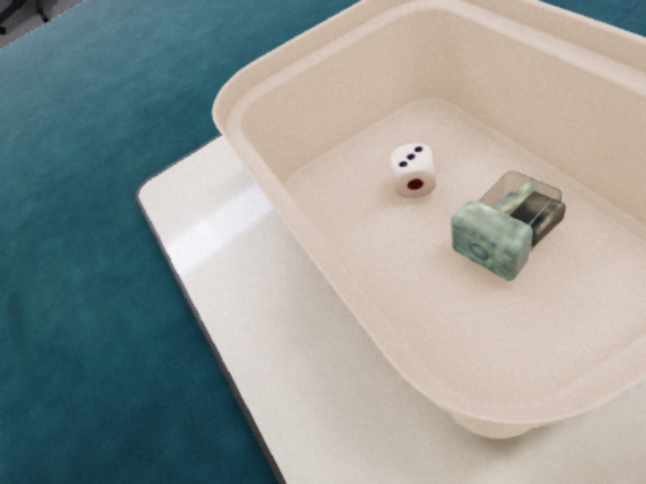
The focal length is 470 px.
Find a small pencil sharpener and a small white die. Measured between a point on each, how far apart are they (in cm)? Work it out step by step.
Small pencil sharpener: at (479, 223), depth ≈ 16.3 cm
Small white die: at (411, 164), depth ≈ 19.4 cm
Gap across the image ≈ 3.0 cm
Depth gap = 19.4 − 16.3 = 3.1 cm
Total distance = √(gap across the image² + depth gap²) = √(3.0² + 3.1²) = 4.3 cm
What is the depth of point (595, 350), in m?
0.150
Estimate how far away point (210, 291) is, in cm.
21.3
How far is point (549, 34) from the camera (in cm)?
17.3
